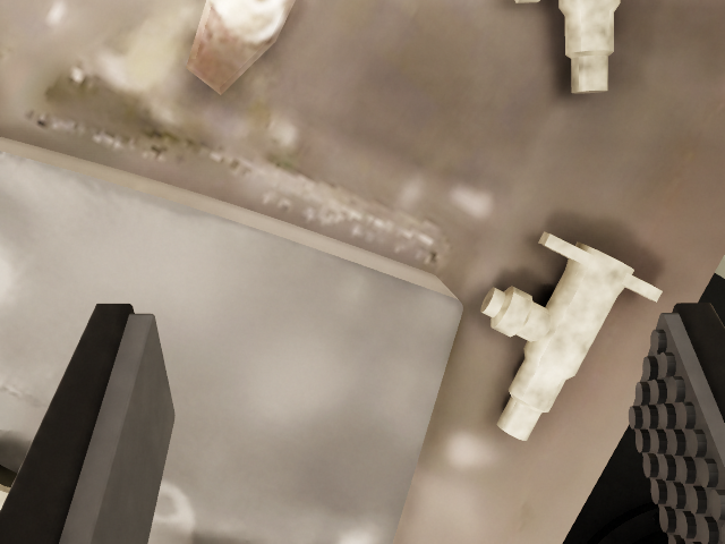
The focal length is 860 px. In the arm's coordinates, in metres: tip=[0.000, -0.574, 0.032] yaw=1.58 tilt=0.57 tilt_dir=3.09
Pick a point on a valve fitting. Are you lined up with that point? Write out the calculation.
Valve fitting: at (597, 31)
Where the gripper would land: (377, 276)
Gap right in the picture ≈ 0.052 m
Gap up in the picture ≈ 0.053 m
Picture right, in the arm's axes = (cos(yaw), sin(yaw)) = (cos(1.58), sin(1.58)) = (-0.009, 1.000)
Picture up, in the arm's axes = (-sin(yaw), cos(yaw)) = (-1.000, -0.009)
Move = gap right * picture right + gap up * picture up = 0.052 * (-0.009, 1.000) + 0.053 * (-1.000, -0.009) = (-0.053, 0.052) m
Target = tip + move = (0.000, -0.574) + (-0.053, 0.052) = (-0.053, -0.522) m
Distance to move = sqrt((-0.053)^2 + 0.052^2) = 0.074 m
Lined up (within 0.02 m)? 0.074 >= 0.02, so no
